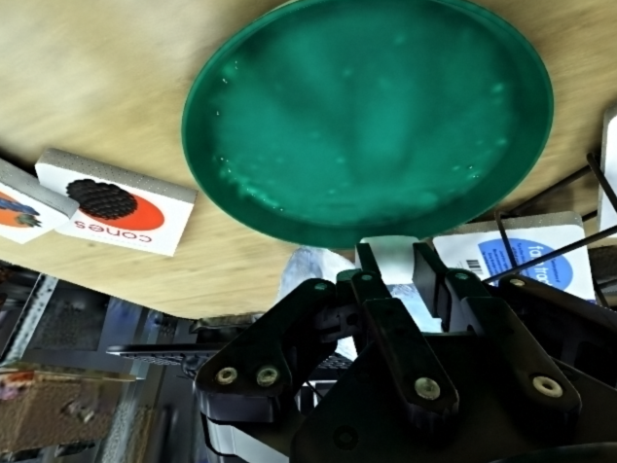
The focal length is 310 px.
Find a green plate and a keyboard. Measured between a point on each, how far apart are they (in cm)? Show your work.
Green plate: at (270, 130), depth ~ 17.0 cm
Keyboard: at (161, 354), depth ~ 52.3 cm
Difference across the image ~ 37.2 cm
Depth difference = 52.3 - 17.0 = 35.3 cm
Distance = sqrt(difference across the image**2 + depth difference**2) = sqrt(37.2**2 + 35.3**2) = 51.3 cm
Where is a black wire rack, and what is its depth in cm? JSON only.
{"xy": [592, 158], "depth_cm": 18.1}
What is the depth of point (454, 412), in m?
0.063
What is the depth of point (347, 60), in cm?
13.6
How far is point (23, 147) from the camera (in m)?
0.189
